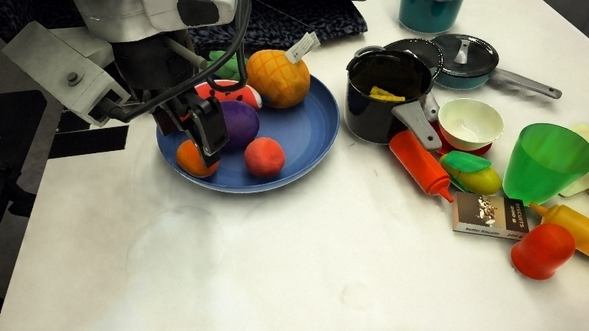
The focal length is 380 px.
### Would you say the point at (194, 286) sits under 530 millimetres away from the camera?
yes

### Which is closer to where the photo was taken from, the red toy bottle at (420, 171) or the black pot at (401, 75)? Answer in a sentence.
Of the red toy bottle at (420, 171) and the black pot at (401, 75), the lower depth value goes to the red toy bottle.

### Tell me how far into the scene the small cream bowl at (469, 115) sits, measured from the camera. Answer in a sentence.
Along the camera's viewing axis, the small cream bowl at (469, 115) is 528 millimetres out.

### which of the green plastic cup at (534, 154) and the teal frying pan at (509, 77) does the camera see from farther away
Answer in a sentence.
Comparing how far the green plastic cup at (534, 154) and the teal frying pan at (509, 77) are from the camera, the farther is the teal frying pan.

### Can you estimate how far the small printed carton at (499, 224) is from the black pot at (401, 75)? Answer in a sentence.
The Euclidean distance from the black pot at (401, 75) to the small printed carton at (499, 224) measures 248 millimetres.

